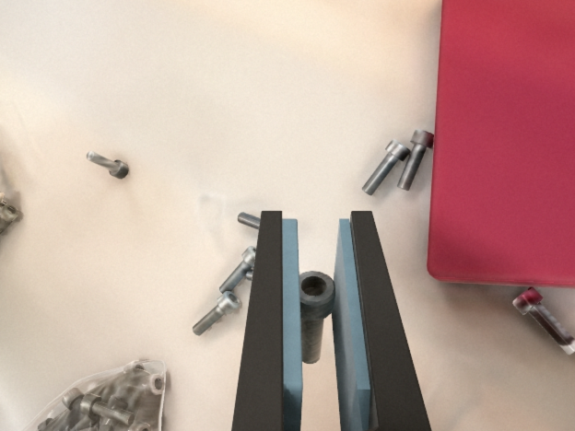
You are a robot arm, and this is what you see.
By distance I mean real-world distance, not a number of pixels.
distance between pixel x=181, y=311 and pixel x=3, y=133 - 19.3 cm.
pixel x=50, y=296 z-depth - 33.5 cm.
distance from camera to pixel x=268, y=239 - 11.4 cm.
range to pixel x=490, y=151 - 23.8 cm.
